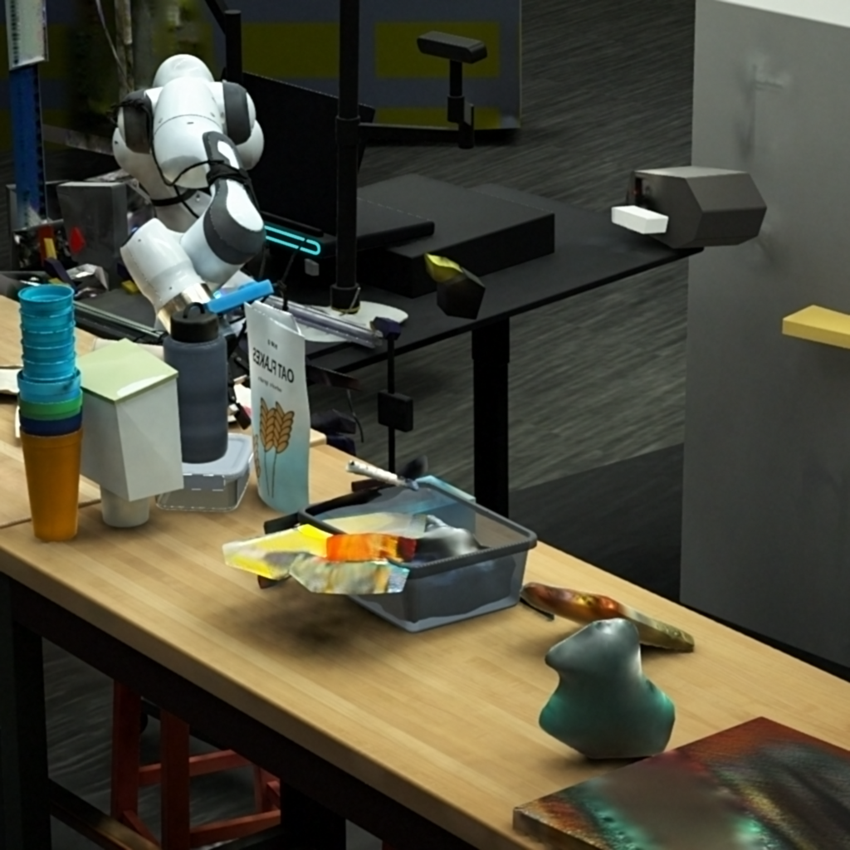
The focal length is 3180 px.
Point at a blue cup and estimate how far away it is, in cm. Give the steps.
Location: (31, 355)
Opposite edges: (22, 352), (74, 348)
Span in the image = √((74 − 22)² + (352 − 348)²) = 52 px
Actual span ≈ 7.0 cm
Depth = focal length × actual span / span in the image = 3180 × 7.0 / 52 = 428.1 cm
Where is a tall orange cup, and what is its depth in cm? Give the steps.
Location: (60, 482)
Opposite edges: (27, 483), (79, 481)
Span in the image = √((79 − 27)² + (483 − 481)²) = 52 px
Actual span ≈ 7.1 cm
Depth = focal length × actual span / span in the image = 3180 × 7.1 / 52 = 434.2 cm
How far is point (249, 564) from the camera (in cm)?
405.2
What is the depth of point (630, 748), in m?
3.70
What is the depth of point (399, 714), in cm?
384.8
